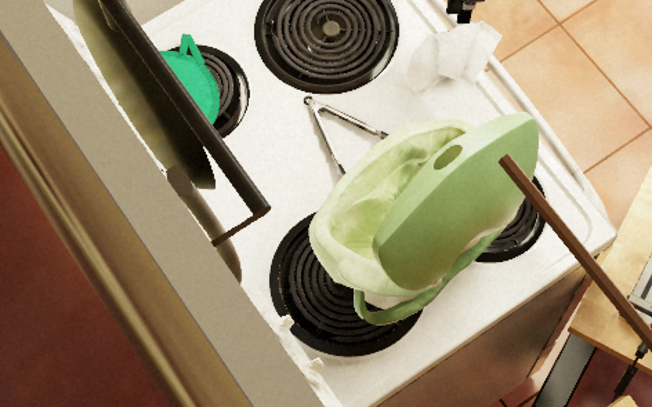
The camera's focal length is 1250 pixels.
Of the large coil stove burner located at (334, 26) and the trash can located at (405, 243), which is a longer way from the camera?
=> That's the large coil stove burner.
The white tissue paper located at (431, 65) farther than the point at (351, 188) by?
=> It's 30 cm farther away.
The point at (217, 206) from the trash can located at (405, 243), distance?
=> They're about 52 cm apart.
